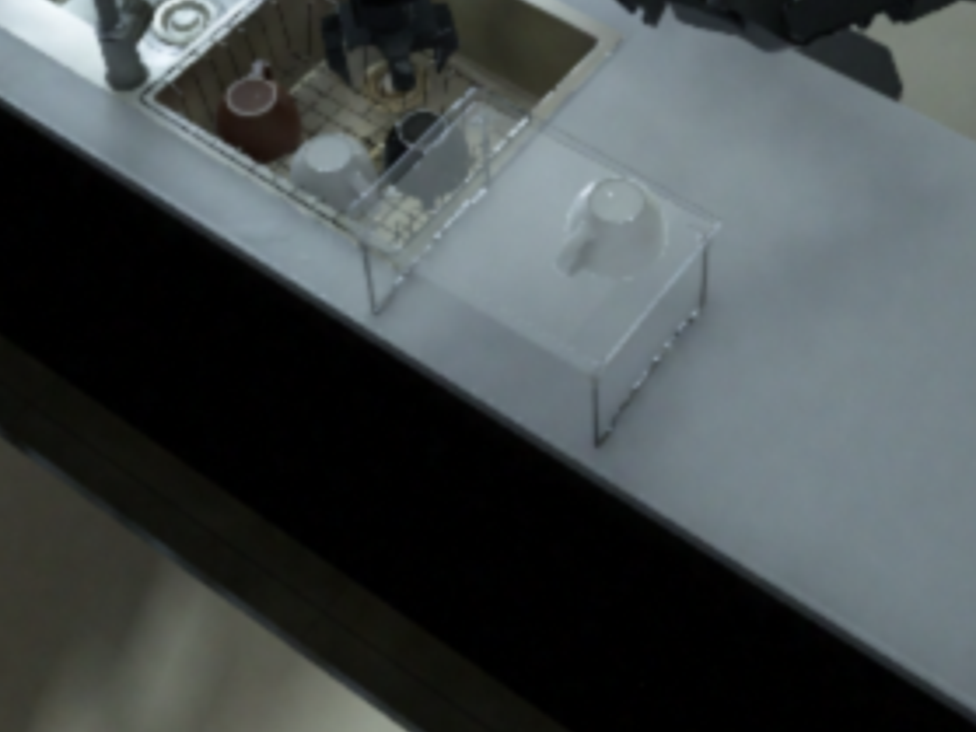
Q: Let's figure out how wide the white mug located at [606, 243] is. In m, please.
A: 0.10 metres
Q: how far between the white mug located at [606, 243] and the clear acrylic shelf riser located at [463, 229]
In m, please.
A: 0.16 metres
